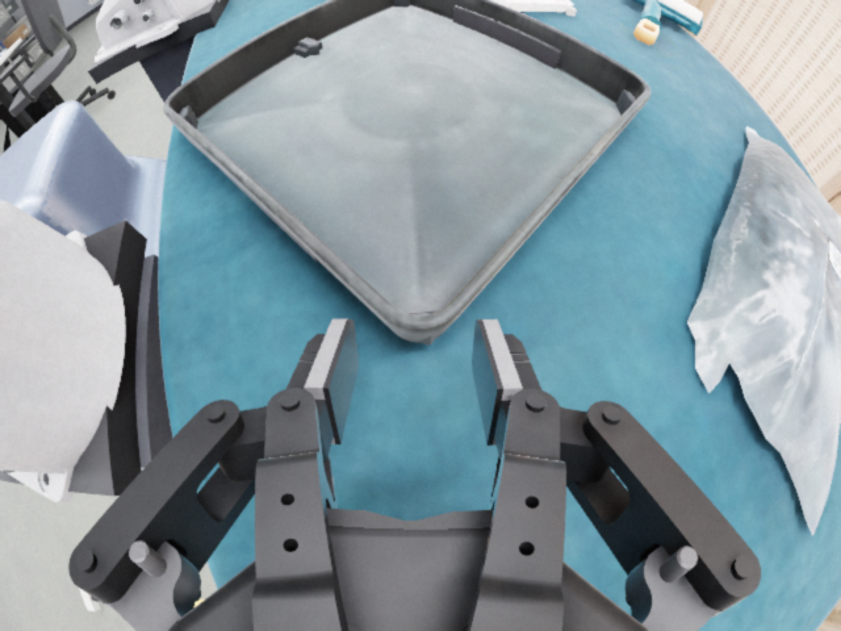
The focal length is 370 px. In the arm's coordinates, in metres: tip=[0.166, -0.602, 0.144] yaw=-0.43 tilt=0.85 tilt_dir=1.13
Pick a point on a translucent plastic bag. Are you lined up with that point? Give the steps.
Translucent plastic bag: pixel (794, 339)
Where the gripper would land if it went straight down: (415, 377)
Gap right in the image ≈ 0.240 m
Gap up in the image ≈ 0.004 m
Image right, in the arm's axes = (cos(yaw), sin(yaw)) = (cos(-0.43), sin(-0.43)) = (0.909, -0.417)
Image up, in the arm's axes = (-sin(yaw), cos(yaw)) = (0.417, 0.909)
Move = gap right × image right + gap up × image up = 0.240 × (0.909, -0.417) + 0.004 × (0.417, 0.909) = (0.220, -0.096) m
New position = tip + move = (0.166, -0.602) + (0.220, -0.096) = (0.386, -0.698) m
Length of the move = √(0.220² + (-0.096)²) = 0.240 m
Lined up (within 0.02 m)? 0.240 ≥ 0.02, so no
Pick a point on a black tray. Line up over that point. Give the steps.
Black tray: pixel (401, 153)
Where the gripper would land if it went straight down: (415, 377)
Gap right in the image ≈ -0.009 m
Gap up in the image ≈ 0.141 m
Image right, in the arm's axes = (cos(yaw), sin(yaw)) = (cos(-0.43), sin(-0.43)) = (0.909, -0.417)
Image up, in the arm's axes = (-sin(yaw), cos(yaw)) = (0.417, 0.909)
Move = gap right × image right + gap up × image up = -0.009 × (0.909, -0.417) + 0.141 × (0.417, 0.909) = (0.051, 0.132) m
New position = tip + move = (0.166, -0.602) + (0.051, 0.132) = (0.217, -0.470) m
Length of the move = √(0.051² + 0.132²) = 0.142 m
Lined up before moving (within 0.02 m)? 0.142 ≥ 0.02, so no
